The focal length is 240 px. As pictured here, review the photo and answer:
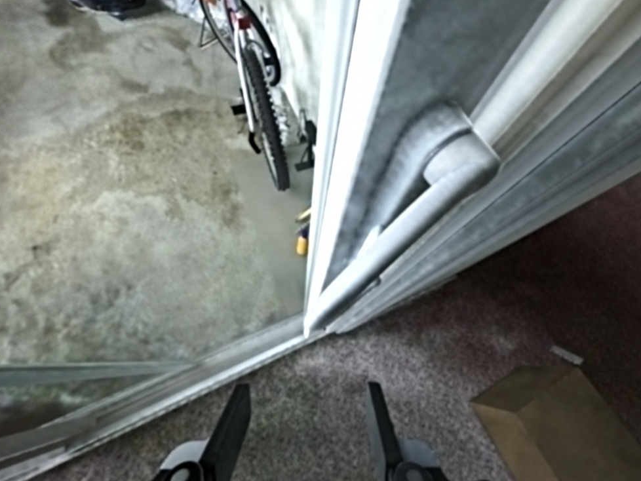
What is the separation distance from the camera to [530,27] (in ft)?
0.245

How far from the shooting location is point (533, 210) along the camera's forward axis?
0.193 meters

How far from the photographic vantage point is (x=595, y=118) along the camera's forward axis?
0.403 ft

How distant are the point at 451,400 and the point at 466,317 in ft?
1.205

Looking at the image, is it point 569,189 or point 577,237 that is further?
point 577,237

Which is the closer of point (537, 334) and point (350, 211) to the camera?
point (350, 211)

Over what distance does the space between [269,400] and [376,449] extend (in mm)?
1033

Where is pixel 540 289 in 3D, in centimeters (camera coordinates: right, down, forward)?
(115.5, 25.7, 123.1)

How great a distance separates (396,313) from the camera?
1129 mm

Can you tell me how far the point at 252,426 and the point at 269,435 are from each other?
0.074 meters

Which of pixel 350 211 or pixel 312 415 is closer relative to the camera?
pixel 350 211

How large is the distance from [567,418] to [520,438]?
0.166 metres

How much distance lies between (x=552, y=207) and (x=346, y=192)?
18.9 cm

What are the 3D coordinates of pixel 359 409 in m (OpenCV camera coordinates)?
(0.160, 0.669, 0.954)

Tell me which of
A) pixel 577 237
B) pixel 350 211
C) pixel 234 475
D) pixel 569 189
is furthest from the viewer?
pixel 577 237

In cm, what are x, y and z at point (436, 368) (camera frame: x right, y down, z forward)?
(51.1, 55.4, 103.7)

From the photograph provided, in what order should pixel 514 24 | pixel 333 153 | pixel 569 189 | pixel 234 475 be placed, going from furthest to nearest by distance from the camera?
pixel 234 475 → pixel 569 189 → pixel 333 153 → pixel 514 24

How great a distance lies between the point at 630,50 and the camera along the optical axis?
7.8 cm

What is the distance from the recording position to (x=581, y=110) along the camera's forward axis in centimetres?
10.4

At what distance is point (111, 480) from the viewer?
2.712 feet

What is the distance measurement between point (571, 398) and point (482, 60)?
123.0 cm

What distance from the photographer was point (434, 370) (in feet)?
3.388

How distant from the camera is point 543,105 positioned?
0.337 ft
